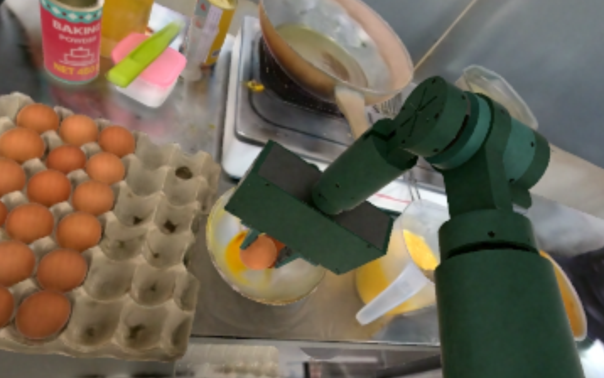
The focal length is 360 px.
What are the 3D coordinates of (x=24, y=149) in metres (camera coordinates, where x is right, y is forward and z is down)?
(-0.333, 0.459, -0.049)

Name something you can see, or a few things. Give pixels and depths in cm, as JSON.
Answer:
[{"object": "light brown egg", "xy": [255, 253], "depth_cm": 46.8}, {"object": "egg tray", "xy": [144, 297], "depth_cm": 47.9}, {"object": "wok", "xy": [311, 24], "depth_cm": 74.1}, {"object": "red open tin can", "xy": [70, 34], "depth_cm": 51.9}]

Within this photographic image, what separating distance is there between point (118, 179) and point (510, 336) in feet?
1.63

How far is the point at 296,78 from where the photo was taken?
1.913 feet

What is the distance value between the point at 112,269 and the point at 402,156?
0.39 m

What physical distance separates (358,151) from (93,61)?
50.9 centimetres

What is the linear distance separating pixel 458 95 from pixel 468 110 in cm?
1.1

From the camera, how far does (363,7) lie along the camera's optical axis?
73.8cm

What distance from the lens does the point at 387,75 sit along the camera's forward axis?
2.367ft

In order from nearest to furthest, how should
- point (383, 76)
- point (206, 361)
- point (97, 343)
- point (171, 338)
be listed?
point (97, 343) < point (171, 338) < point (383, 76) < point (206, 361)

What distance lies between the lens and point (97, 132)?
20.60 inches

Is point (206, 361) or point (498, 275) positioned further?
point (206, 361)

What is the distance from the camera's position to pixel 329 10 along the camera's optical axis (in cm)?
74.7

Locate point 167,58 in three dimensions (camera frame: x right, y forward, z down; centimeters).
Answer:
(-22.4, 62.5, -22.2)

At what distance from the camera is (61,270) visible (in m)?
0.41

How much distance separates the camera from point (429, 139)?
0.714 feet

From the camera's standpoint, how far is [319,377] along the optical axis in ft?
3.97

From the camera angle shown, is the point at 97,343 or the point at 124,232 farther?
the point at 124,232
